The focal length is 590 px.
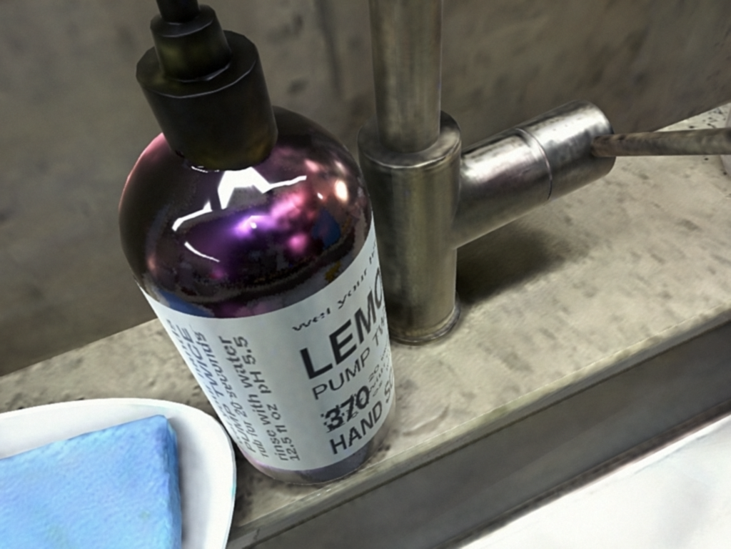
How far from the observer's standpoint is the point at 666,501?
37.5 centimetres

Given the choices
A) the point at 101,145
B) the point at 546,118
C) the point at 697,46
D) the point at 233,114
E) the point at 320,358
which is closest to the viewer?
the point at 233,114

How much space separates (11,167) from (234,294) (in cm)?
13.5

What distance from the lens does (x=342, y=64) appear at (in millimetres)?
250

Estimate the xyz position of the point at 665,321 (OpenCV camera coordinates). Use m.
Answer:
(0.143, 0.022, 0.279)

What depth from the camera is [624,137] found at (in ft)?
0.768

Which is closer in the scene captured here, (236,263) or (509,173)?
(236,263)

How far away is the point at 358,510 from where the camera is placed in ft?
0.873

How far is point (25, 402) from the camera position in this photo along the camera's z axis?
0.928 ft

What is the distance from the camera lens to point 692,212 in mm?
322

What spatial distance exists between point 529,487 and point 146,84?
12.46 inches

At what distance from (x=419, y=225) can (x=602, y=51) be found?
16.2 cm

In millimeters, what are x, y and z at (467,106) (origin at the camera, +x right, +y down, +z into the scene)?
(51, -84, 294)

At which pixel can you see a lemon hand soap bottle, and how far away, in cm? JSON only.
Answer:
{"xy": [208, 203], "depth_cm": 14.4}

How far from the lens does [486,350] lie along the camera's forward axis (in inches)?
10.93

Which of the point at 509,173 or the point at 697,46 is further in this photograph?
the point at 697,46

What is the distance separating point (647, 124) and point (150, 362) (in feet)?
1.047

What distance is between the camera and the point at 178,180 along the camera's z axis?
5.82 inches
